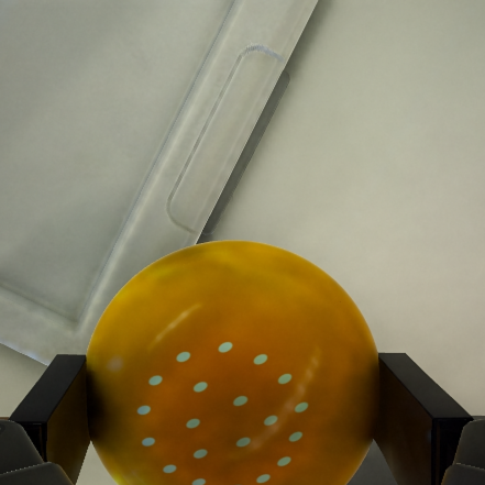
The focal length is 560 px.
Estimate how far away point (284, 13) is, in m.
0.185
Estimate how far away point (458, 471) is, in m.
0.071
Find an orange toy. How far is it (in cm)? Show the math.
Pixel: (260, 394)
Endpoints: (85, 383), (379, 383)
Apparent size = 379 - 85 = 294 px
True size: about 6.6 cm
Depth = focal length * true size / apparent size = 560 * 6.6 / 294 = 12.6 cm
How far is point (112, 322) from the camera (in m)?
0.127
